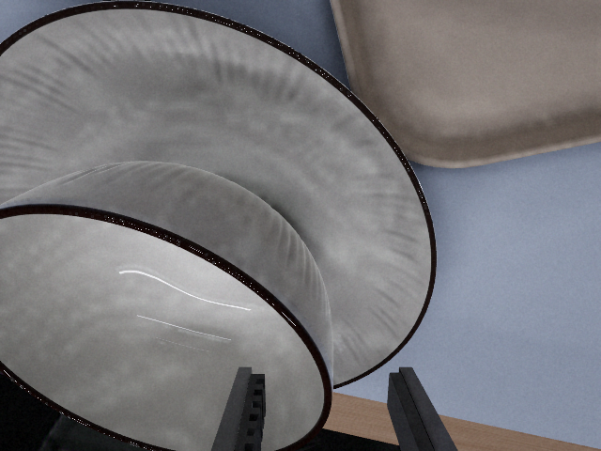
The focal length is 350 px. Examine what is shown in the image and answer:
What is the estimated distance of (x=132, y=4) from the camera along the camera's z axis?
0.09 metres

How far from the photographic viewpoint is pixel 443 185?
133mm

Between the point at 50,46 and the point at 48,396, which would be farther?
the point at 48,396

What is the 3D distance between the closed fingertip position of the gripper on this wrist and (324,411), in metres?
0.008

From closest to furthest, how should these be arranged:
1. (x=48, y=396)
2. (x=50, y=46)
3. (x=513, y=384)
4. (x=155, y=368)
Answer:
(x=50, y=46)
(x=48, y=396)
(x=155, y=368)
(x=513, y=384)

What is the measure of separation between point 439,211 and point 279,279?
0.280 ft

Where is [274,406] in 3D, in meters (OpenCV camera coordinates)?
(-0.010, 0.071, 0.138)

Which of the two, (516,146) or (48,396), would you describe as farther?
(48,396)

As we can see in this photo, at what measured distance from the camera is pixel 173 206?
0.08 metres

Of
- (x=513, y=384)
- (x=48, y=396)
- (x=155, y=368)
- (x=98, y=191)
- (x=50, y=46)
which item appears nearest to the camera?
(x=98, y=191)

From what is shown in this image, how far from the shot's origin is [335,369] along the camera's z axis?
0.555 feet

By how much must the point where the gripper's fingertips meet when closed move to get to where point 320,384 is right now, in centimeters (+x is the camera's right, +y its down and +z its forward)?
(0.0, 0.7, 1.8)

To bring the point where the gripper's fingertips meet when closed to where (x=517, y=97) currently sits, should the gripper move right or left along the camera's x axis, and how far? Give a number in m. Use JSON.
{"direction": "right", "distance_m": 0.061}

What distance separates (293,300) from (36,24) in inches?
3.86

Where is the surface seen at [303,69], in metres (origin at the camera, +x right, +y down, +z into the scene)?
(0.001, -0.040, 0.091)

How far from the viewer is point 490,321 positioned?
17.0 centimetres

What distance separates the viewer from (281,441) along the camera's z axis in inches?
4.89

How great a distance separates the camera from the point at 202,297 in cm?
16.6

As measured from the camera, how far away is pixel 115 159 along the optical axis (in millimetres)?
140

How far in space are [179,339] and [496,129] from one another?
0.517 ft

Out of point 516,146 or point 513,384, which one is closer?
point 516,146

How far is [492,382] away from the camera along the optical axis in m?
0.20

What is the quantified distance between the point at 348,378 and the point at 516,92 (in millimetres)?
133

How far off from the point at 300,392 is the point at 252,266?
0.07 metres

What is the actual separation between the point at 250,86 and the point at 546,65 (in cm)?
8.8

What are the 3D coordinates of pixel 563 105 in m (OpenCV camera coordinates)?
(0.082, -0.037, 0.109)

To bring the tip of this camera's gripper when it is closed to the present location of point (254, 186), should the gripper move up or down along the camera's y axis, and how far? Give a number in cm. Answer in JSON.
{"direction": "up", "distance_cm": 6.1}
